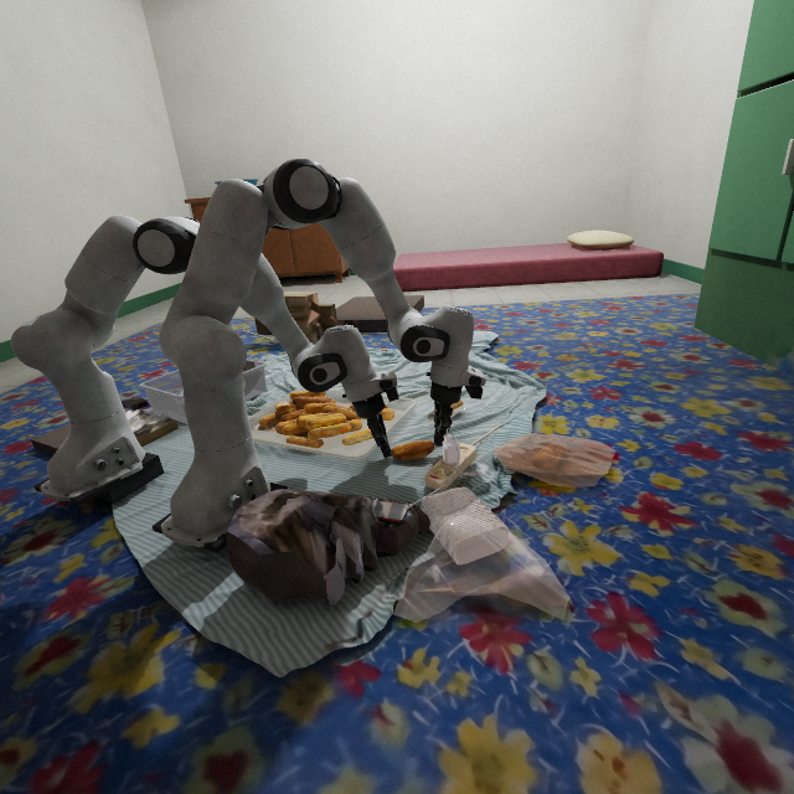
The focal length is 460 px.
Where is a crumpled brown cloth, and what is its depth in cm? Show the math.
Pixel: (336, 544)
Endpoints: (227, 544), (399, 552)
Size in pixels = sqrt((399 - 227)^2 + (552 - 544)^2) = 172 px
Physical size: about 30.1 cm
Depth = focal length * physical size / size in pixels = 460 * 30.1 / 172 = 80.5 cm
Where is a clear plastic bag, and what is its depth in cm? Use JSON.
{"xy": [449, 560], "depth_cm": 78.1}
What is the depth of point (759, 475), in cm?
101.2
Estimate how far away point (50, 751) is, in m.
0.587
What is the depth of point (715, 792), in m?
0.498
